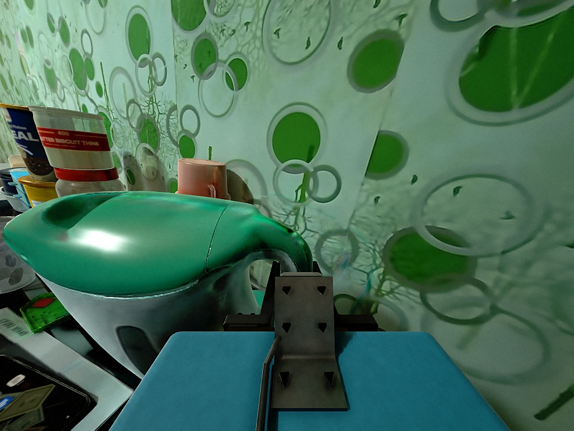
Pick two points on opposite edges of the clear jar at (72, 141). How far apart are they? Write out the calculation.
Real size ≈ 11.1 cm
Endpoints: (69, 169), (75, 116)
Size in the image = √((75 - 69)² + (169 - 116)²) = 53 px
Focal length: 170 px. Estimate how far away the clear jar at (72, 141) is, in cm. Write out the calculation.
Depth = focal length × real size / size in the image = 170 × 11.1 / 53 = 35.6 cm
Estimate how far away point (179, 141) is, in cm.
43.7
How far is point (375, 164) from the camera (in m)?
0.258
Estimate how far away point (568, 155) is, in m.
0.179
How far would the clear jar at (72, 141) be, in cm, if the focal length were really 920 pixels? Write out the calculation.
Depth = focal length × real size / size in the image = 920 × 11.1 / 53 = 192.7 cm
